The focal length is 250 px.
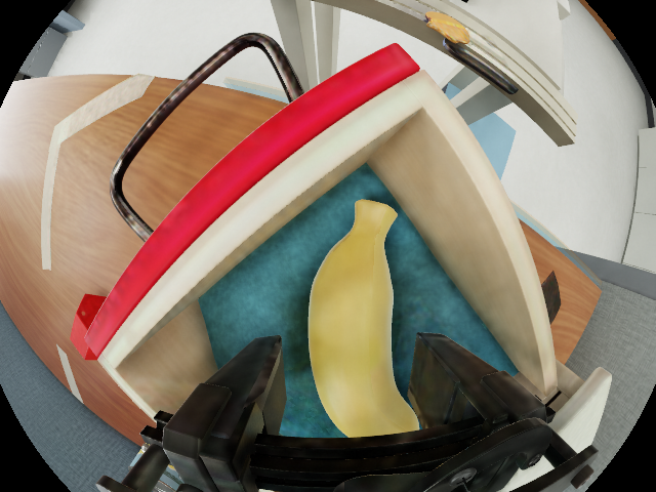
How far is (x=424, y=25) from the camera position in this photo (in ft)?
0.337

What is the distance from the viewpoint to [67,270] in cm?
13.4

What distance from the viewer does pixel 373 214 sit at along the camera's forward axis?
8.2 cm

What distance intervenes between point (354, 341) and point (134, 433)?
32.7cm

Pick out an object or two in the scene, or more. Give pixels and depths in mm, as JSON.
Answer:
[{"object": "white drawer cabinet", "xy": [366, 97], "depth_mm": 37}, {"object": "yellow banana", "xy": [368, 385], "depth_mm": 69}]

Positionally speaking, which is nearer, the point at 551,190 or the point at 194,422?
the point at 194,422

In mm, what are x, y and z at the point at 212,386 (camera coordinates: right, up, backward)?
(-25, -30, -43)

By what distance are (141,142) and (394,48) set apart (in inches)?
4.07

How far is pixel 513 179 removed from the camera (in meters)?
0.839

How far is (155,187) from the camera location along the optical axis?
12.4 centimetres

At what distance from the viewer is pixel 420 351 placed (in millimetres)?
71

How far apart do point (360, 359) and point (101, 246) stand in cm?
19.5

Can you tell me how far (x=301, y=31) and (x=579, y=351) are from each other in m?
0.539

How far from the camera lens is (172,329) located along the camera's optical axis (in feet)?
0.262

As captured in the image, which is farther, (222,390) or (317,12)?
(317,12)

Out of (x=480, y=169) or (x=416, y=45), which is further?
(x=416, y=45)

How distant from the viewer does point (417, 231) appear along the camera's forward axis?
9.9cm

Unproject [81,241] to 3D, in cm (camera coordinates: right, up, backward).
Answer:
(-20.4, 0.4, -13.0)
